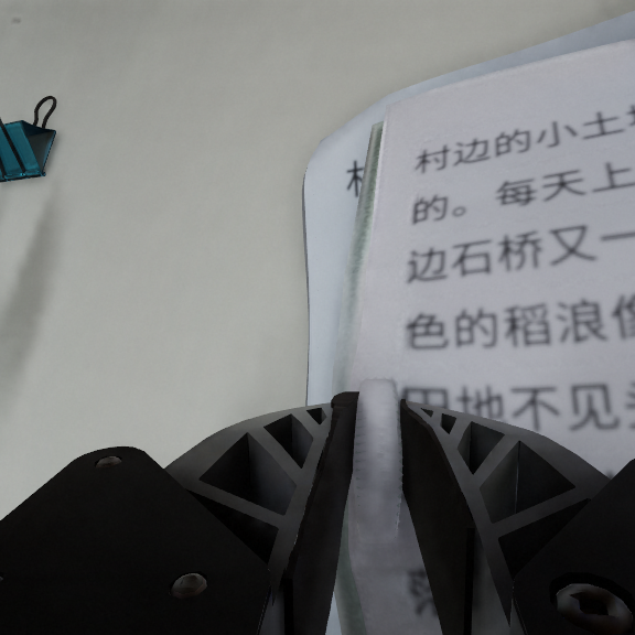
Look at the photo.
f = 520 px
**How far are you from the teal binder clip at <27, 160>? Measure from the fingertips.**
0.283m from the fingertips.

